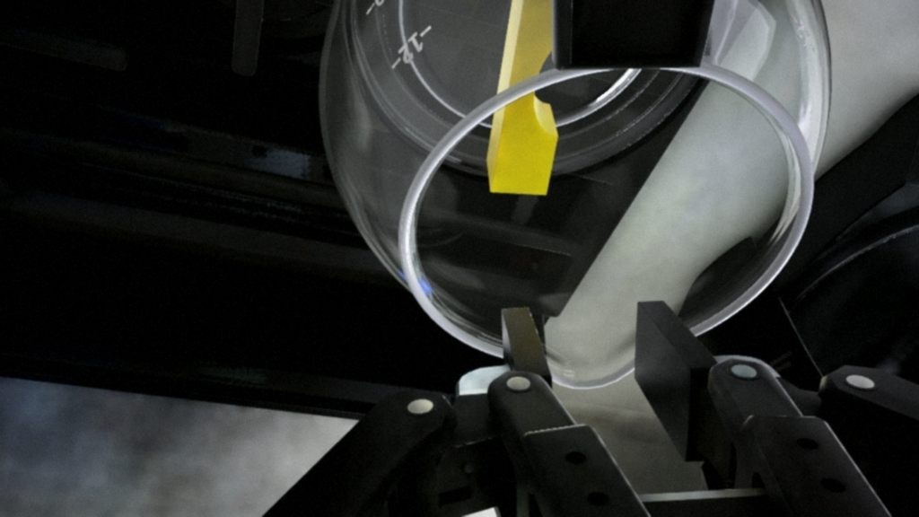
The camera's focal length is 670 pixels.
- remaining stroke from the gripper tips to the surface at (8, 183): 6.3 inches
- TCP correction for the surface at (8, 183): 9.4 inches to the left / 0.4 inches up
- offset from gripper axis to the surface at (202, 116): 6.4 inches to the left / 1.4 inches up
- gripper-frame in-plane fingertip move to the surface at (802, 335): 7.1 inches to the right / 3.7 inches down
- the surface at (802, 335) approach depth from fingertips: 8.1 inches
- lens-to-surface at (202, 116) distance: 14.1 inches
